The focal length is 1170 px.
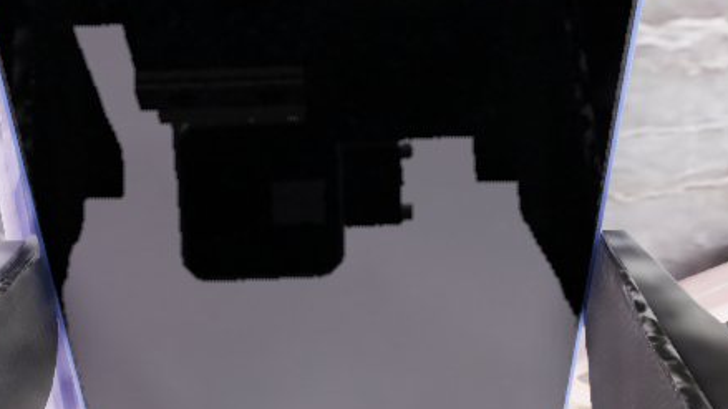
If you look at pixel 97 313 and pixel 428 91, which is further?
pixel 97 313

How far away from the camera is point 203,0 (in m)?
0.122

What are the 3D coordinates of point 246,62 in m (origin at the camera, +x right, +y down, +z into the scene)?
(-0.013, -0.016, 0.128)

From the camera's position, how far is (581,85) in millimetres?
132

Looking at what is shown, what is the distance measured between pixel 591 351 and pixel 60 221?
7.0cm

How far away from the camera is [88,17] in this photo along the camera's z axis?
12.3 cm

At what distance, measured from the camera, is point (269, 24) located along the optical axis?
0.409 feet

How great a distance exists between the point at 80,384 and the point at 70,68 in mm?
54

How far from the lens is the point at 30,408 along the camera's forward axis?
0.146 metres

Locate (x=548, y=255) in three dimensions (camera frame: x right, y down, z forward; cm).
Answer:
(2.3, 0.7, 15.0)

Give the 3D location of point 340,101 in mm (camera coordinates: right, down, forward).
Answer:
(-3, -12, 132)

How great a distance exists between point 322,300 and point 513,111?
0.124 ft

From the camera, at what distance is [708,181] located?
0.657 feet

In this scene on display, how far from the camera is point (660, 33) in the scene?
18.1cm

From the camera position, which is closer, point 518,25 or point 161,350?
point 518,25

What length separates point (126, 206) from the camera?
0.141m

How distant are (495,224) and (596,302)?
18 mm

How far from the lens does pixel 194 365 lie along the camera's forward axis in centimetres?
16.1

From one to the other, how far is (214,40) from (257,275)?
0.036m
